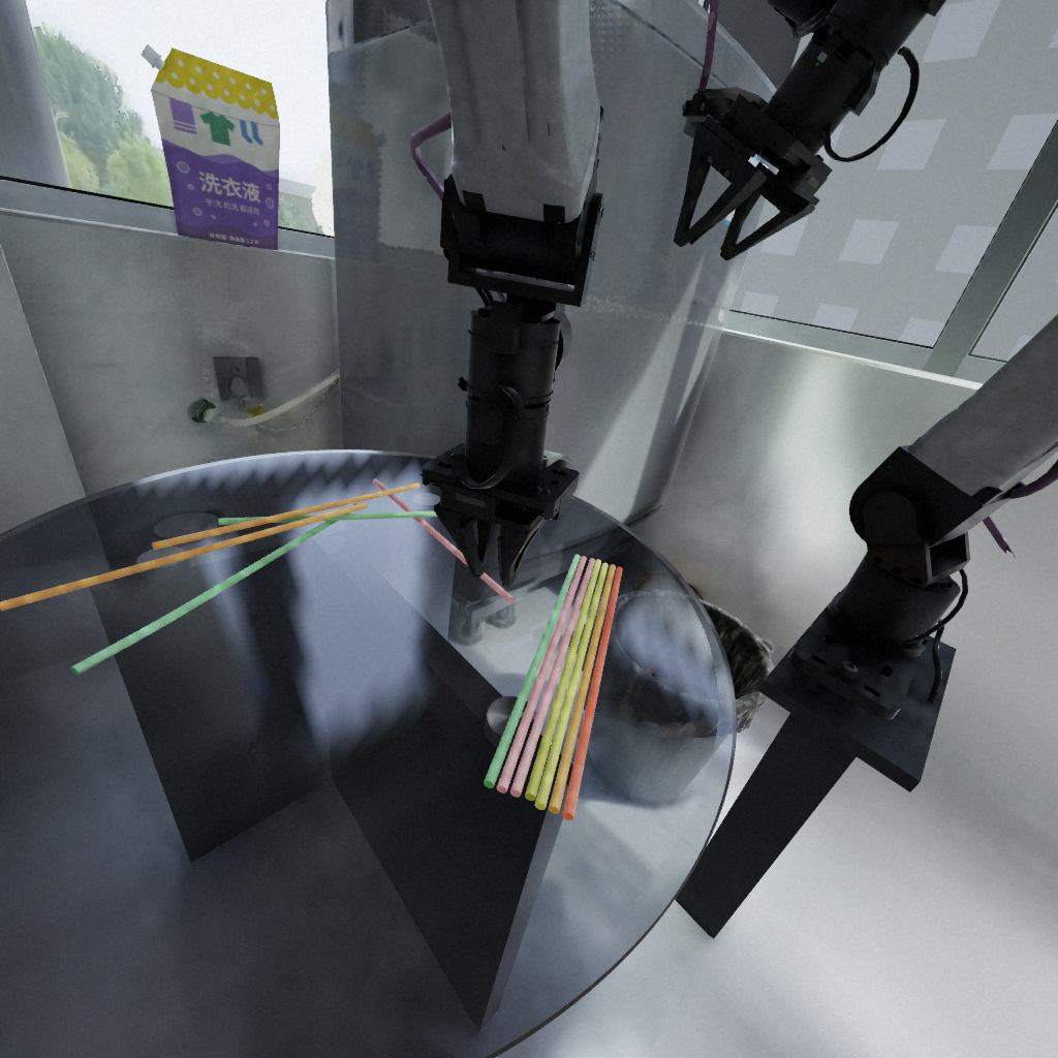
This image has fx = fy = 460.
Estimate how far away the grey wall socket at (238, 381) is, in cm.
95.3
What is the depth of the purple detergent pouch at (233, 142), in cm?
83.7
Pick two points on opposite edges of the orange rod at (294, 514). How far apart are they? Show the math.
Actual span ≈ 25.6 cm
Edge pixels: (152, 546), (420, 486)
Span in the image = sqrt((420 - 152)^2 + (546 - 486)^2) = 275 px
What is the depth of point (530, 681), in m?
0.32
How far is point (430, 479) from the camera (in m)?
0.34
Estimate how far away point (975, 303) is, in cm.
79.6
